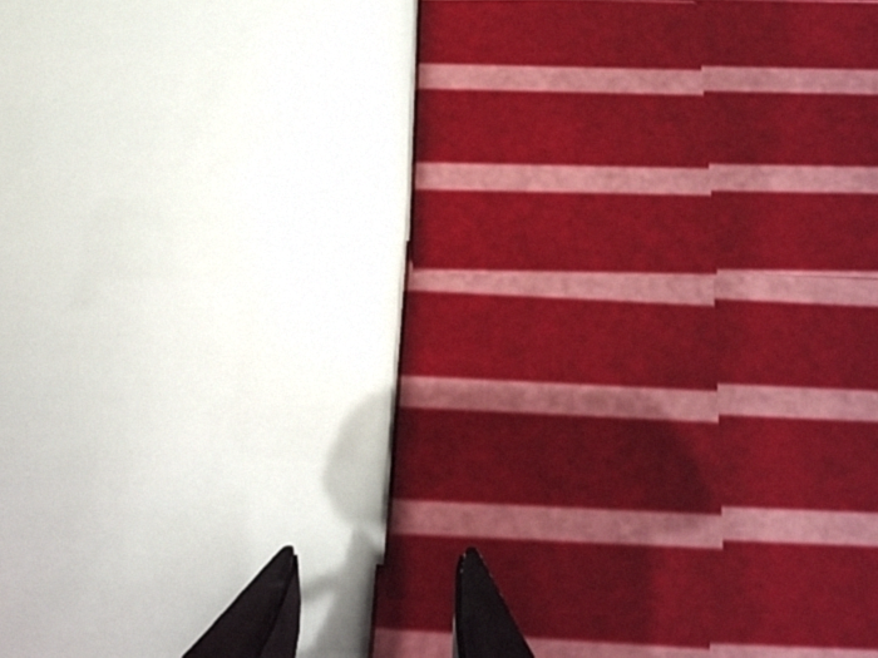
> Is pixel (820, 281) located on the left relative to the gripper in this image? True or false?
false
> How far is it, along the gripper's heading, from the fingertips to pixel (719, 307)? Tell me briefly.
To be level with pixel (719, 307), the gripper must still advance 1.9 inches.
> Does the TCP fall short of pixel (785, 312) after 0.9 inches along its heading? True or false?
true
> Does pixel (719, 307) lie on the left-hand or right-hand side of the gripper? Tell me briefly.
In the photo, pixel (719, 307) is found to the right of the gripper.
